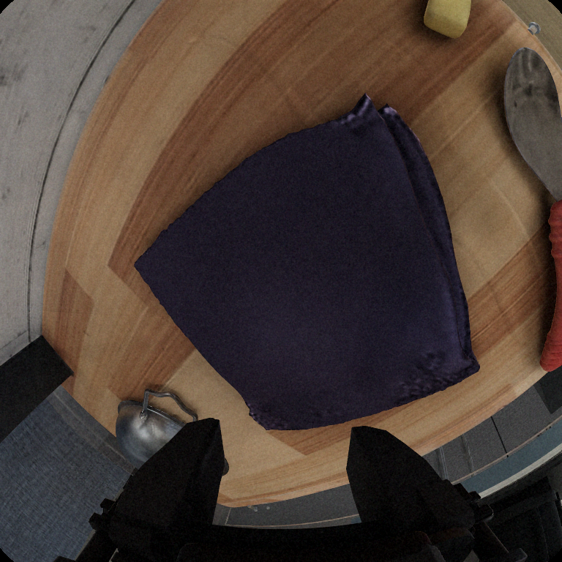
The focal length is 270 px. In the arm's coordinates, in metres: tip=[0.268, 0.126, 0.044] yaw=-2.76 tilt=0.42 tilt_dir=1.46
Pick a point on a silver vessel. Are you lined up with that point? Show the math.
Silver vessel: pixel (146, 420)
Where the gripper would land: (301, 397)
Error right in the image ≈ -0.097 m
Error up in the image ≈ -0.052 m
Image right, in the arm's axes = (cos(yaw), sin(yaw)) = (cos(-2.76), sin(-2.76)) = (-0.928, -0.372)
Image up, in the arm's axes = (-sin(yaw), cos(yaw)) = (0.372, -0.928)
Move = error right · image right + error up · image up = -0.097 · (-0.928, -0.372) + (-0.052) · (0.372, -0.928) = (0.071, 0.084) m
New position = tip + move = (0.268, 0.126) + (0.071, 0.084) = (0.339, 0.210) m
Length of the move = √(0.071² + 0.084²) = 0.110 m
Lined up (within 0.02 m)? 0.110 ≥ 0.02, so no
